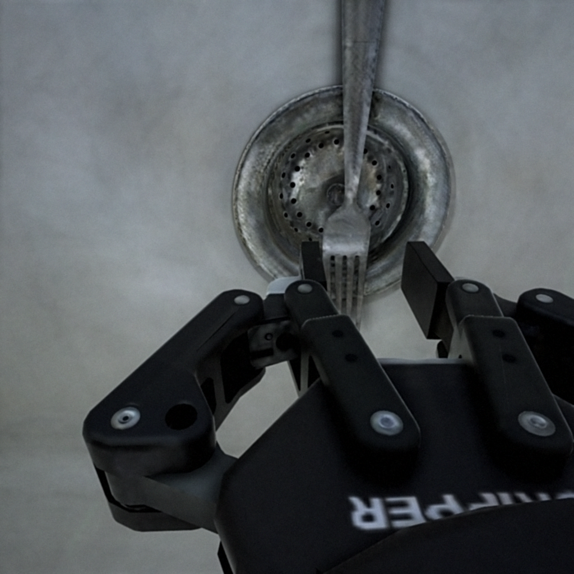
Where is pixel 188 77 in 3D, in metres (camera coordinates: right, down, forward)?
(-0.046, -0.098, 0.195)

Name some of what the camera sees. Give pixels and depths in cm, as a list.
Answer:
- silver fork (360, 20): 18.1 cm

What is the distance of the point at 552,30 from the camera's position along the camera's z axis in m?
0.187

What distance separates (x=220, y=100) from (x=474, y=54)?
119 millimetres

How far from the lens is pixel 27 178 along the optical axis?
0.697ft

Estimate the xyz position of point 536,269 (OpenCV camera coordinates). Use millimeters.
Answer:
(141, -10, 236)

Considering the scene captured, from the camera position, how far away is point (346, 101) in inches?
7.68

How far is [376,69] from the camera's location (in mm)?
195

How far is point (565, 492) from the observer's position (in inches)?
2.64

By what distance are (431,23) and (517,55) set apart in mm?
43

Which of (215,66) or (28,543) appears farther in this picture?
(28,543)

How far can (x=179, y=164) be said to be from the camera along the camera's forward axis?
212 millimetres

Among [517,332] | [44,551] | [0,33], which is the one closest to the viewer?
[517,332]

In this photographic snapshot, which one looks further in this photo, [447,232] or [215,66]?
[447,232]

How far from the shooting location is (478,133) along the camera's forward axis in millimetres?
207

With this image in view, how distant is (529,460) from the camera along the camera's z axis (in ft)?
0.224

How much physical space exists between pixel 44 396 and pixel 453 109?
0.292 metres
